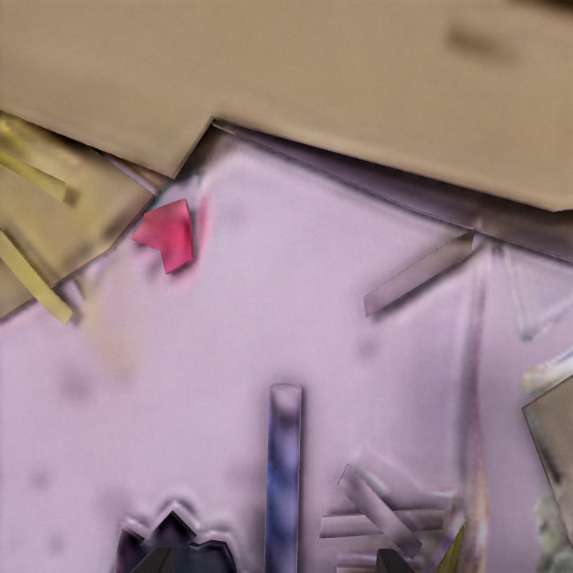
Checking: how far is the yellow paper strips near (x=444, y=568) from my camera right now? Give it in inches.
5 in, roughly.

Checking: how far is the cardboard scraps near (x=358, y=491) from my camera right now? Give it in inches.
5 in, roughly.

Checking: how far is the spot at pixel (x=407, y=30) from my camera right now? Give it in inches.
5 in, roughly.

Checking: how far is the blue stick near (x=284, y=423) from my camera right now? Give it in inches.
5 in, roughly.

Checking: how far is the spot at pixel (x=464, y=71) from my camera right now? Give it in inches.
5 in, roughly.

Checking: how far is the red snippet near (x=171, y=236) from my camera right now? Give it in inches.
6 in, roughly.

